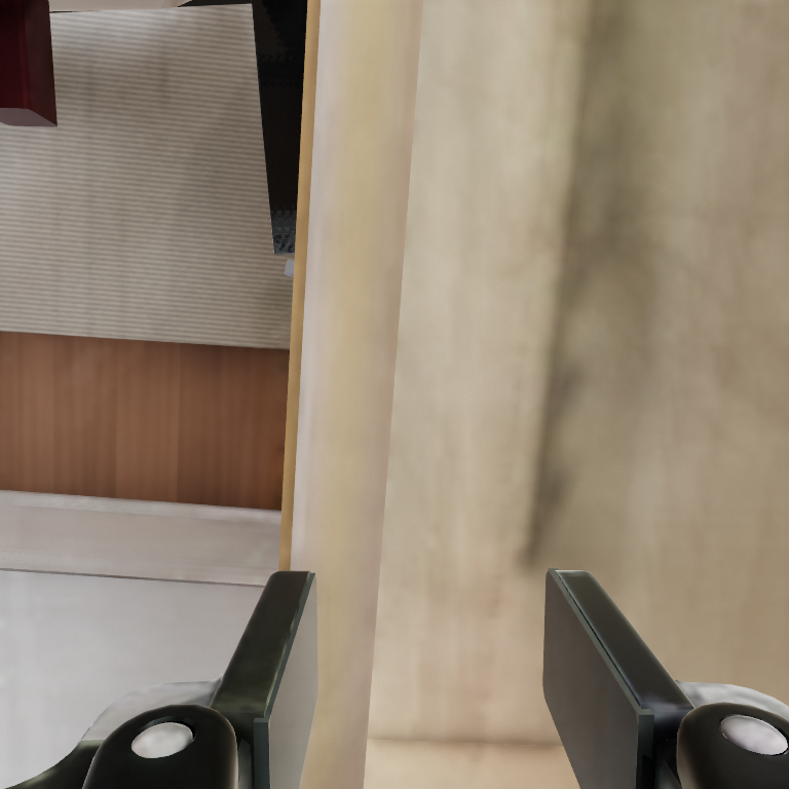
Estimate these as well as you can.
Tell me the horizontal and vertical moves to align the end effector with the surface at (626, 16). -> 9.3 cm to the right, then 17.8 cm up.
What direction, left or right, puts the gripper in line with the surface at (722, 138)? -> Right.
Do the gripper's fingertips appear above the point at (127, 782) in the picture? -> Yes.
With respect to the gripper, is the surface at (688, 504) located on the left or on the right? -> Right.
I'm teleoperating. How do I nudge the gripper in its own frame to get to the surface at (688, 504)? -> 13.6 cm to the right, then 3.9 cm down, then 19.6 cm forward.
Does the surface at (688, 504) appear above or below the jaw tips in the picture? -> Above.
